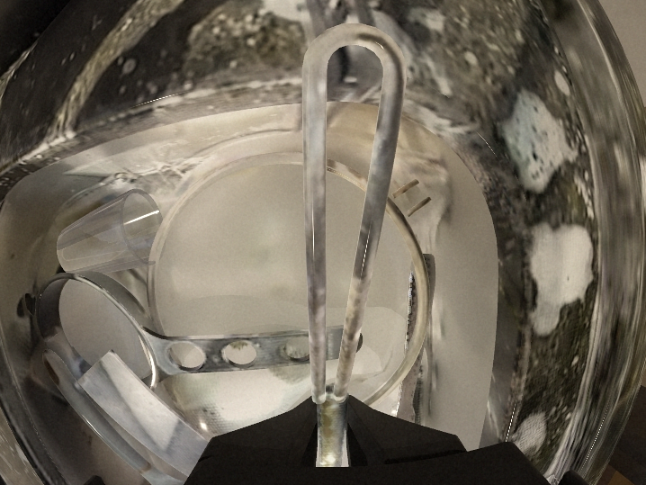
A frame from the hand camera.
<question>What's the camera's distance to the long metal utensil at <391, 99>? Don't use digits.</question>
<answer>Two inches</answer>
<question>What is the depth value of the small drinking glass at <110, 242>? Don't use digits.</question>
<answer>Five inches</answer>
<question>please estimate depth for the surface at <249, 119>
Don't use digits.</question>
<answer>Five inches</answer>
